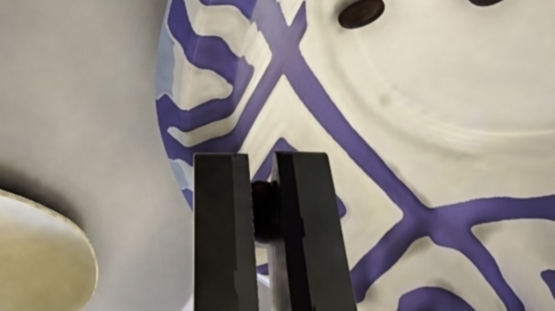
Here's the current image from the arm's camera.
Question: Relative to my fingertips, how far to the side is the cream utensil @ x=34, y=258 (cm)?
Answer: Looks like 4.9 centimeters to the left.

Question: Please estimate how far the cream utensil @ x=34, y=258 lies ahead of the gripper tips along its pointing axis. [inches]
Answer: 1.6 inches along the approach axis.

